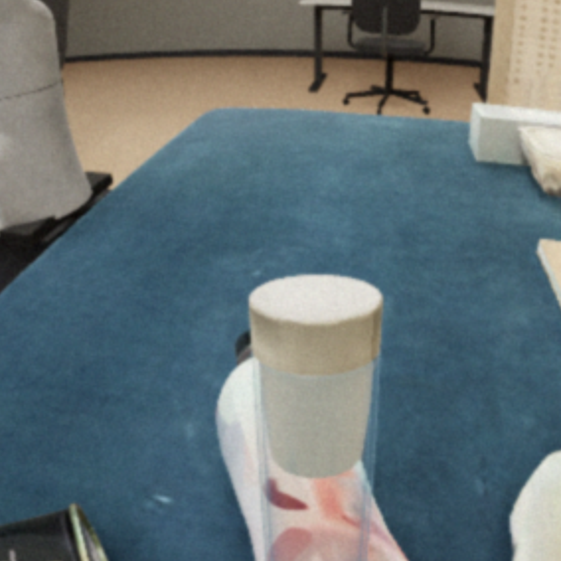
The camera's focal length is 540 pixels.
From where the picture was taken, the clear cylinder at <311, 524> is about 8.6 cm away.
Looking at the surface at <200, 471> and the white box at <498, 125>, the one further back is the white box at <498, 125>.
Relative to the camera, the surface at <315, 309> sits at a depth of 7.7 cm.
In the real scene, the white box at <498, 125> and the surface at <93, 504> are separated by 65.0 cm, point to point.
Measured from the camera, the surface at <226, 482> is 28.9 cm away.
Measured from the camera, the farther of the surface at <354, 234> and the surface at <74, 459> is the surface at <354, 234>.
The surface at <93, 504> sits 27.3 cm from the camera.
